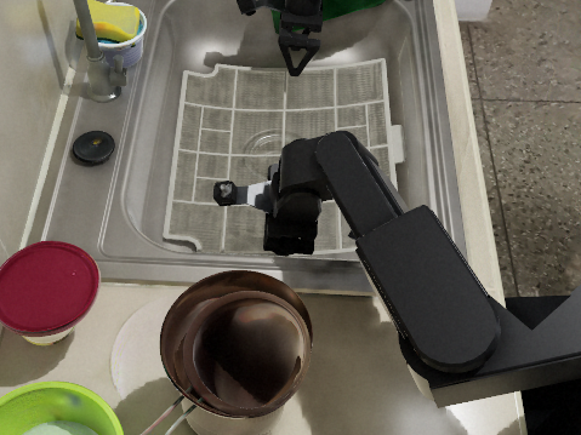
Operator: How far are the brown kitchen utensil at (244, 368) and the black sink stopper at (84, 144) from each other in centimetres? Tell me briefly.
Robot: My estimate is 41.7 centimetres.
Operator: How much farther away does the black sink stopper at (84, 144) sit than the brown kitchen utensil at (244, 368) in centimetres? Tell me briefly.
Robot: Just about 21.6 centimetres.
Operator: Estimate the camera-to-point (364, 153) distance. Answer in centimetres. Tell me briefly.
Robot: 81.7 centimetres from the camera.
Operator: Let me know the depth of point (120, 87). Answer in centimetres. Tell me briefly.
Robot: It's 105.5 centimetres away.
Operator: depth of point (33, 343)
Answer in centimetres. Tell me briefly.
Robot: Looks like 82.3 centimetres.
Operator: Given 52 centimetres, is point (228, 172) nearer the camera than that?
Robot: no
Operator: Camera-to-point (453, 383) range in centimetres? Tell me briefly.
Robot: It's 63.8 centimetres away.
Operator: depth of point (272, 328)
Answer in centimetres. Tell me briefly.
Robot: That's 73.7 centimetres.
